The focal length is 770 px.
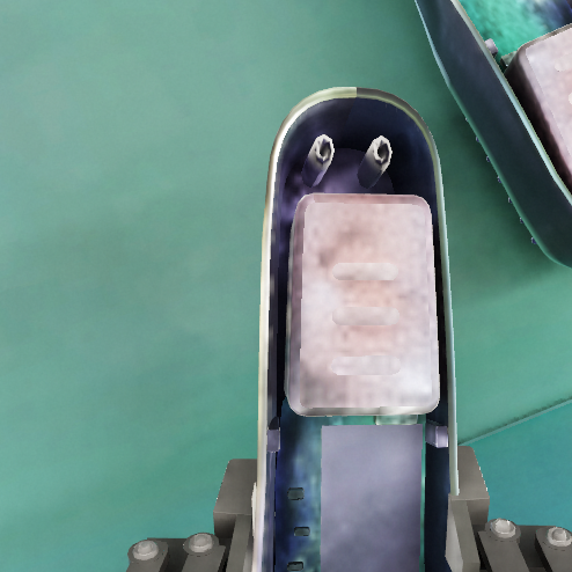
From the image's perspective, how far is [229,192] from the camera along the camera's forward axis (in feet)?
0.84

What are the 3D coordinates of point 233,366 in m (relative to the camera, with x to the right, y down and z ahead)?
(-0.017, 0.026, 0.248)

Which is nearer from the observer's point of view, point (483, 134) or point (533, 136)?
point (533, 136)

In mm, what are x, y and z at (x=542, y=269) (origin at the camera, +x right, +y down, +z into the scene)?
(87, -6, 259)

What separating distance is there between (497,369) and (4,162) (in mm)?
172

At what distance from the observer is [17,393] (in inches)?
9.56

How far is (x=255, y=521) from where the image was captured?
0.495 ft

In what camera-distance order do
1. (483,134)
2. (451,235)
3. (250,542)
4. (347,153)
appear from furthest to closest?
(451,235) > (483,134) > (347,153) > (250,542)

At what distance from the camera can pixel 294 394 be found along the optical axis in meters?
0.15

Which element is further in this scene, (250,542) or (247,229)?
(247,229)

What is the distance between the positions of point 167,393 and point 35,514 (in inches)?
2.07

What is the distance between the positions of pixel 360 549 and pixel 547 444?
0.11 metres

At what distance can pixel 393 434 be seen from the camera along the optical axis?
161 mm

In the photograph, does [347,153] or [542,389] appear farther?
[542,389]

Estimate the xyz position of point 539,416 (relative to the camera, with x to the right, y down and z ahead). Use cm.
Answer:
(8.2, 4.2, 24.6)

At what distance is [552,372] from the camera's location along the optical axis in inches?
9.98

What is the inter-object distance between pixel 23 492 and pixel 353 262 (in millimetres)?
143

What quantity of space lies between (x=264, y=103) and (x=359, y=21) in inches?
1.76

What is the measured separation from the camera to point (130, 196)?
0.25m

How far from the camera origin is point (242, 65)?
0.26 meters

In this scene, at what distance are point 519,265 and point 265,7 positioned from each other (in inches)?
4.84

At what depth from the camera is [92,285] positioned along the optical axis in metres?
0.25

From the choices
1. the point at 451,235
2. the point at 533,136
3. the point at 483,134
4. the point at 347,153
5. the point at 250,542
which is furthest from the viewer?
the point at 451,235
